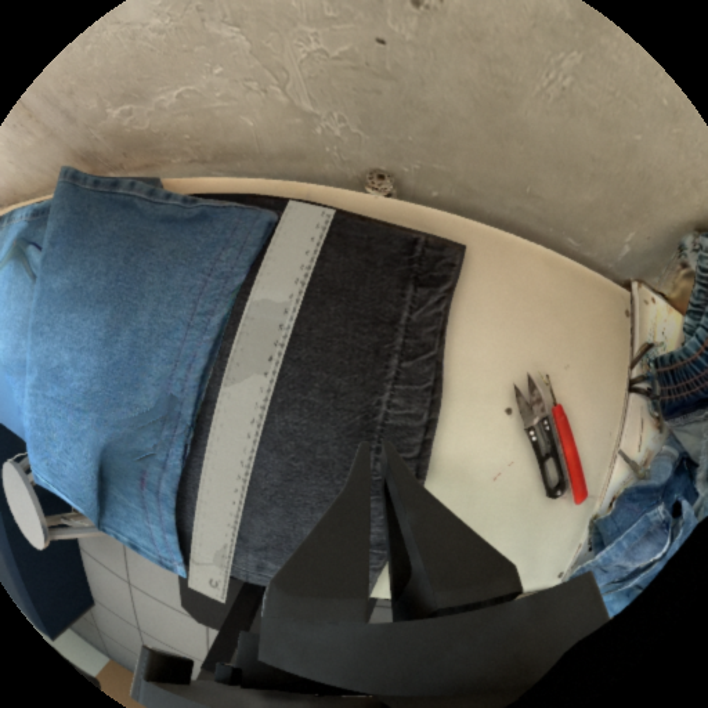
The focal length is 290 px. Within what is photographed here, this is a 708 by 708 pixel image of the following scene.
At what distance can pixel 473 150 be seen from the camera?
0.138 meters

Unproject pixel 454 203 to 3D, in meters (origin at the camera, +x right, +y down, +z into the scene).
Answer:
(0.080, -0.120, 0.201)

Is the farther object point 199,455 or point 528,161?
point 199,455

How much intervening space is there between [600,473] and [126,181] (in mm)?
451

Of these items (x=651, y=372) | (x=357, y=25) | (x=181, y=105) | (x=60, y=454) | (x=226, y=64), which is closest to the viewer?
(x=357, y=25)

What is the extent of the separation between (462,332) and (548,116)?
14.4 cm

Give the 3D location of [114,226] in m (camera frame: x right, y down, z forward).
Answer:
(-0.179, -0.095, 0.149)

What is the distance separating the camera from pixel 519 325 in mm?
180

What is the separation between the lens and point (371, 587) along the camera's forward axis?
0.163 m

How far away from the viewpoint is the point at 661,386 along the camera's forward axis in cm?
13.9

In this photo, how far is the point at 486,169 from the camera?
151mm

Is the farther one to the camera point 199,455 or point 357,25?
point 199,455

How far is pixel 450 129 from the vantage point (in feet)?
0.417

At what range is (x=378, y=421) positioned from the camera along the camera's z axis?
0.559ft

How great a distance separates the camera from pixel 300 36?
77 mm

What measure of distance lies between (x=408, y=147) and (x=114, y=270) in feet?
0.733

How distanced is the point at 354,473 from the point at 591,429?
215mm

